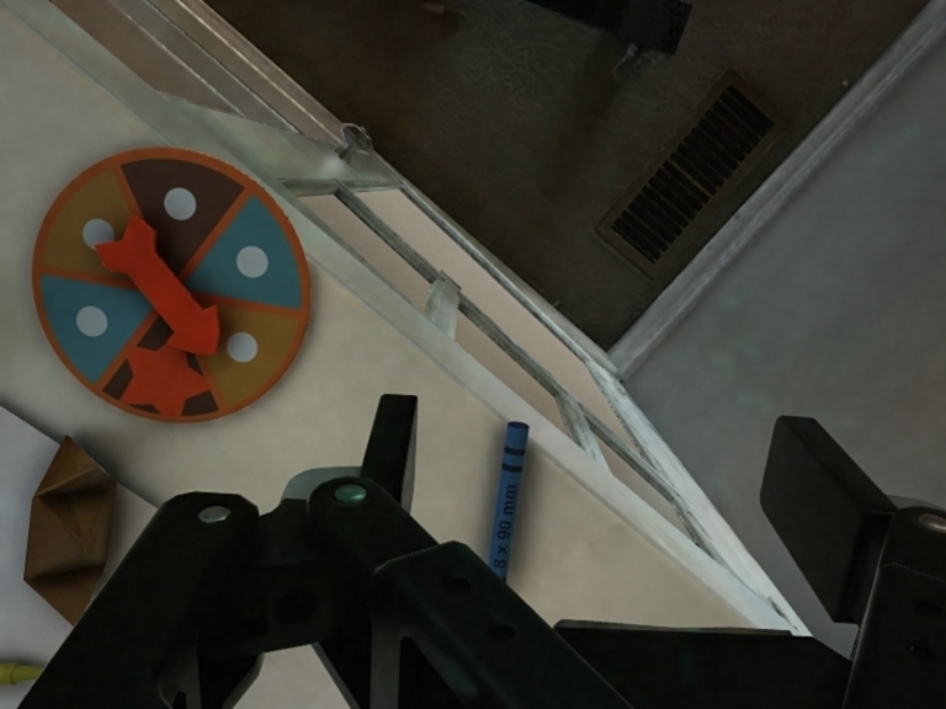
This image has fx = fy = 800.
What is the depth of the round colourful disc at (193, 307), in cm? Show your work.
Physical span ~ 9.7 cm
Opposite edges: (69, 183), (272, 386)
Span in the image = sqrt((272 - 69)**2 + (386 - 183)**2) = 287 px
Distance from the camera = focal length * physical span / span in the image = 800 * 9.7 / 287 = 27.0 cm
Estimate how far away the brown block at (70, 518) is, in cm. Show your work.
Physical span ~ 6.1 cm
Opposite edges: (58, 612), (80, 446)
Span in the image = sqrt((80 - 58)**2 + (612 - 446)**2) = 167 px
Distance from the camera = focal length * physical span / span in the image = 800 * 6.1 / 167 = 29.2 cm
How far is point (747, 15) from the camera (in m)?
1.279
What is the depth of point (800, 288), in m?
1.042
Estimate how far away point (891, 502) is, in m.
0.129
